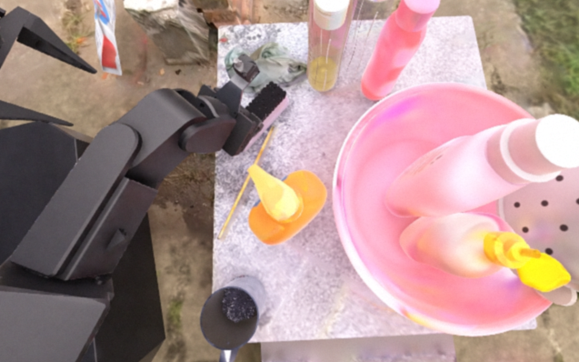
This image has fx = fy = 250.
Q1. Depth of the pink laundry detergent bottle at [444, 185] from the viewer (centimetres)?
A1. 26.5

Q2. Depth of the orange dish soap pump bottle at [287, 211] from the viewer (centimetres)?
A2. 20.7

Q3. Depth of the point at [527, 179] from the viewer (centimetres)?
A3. 20.5

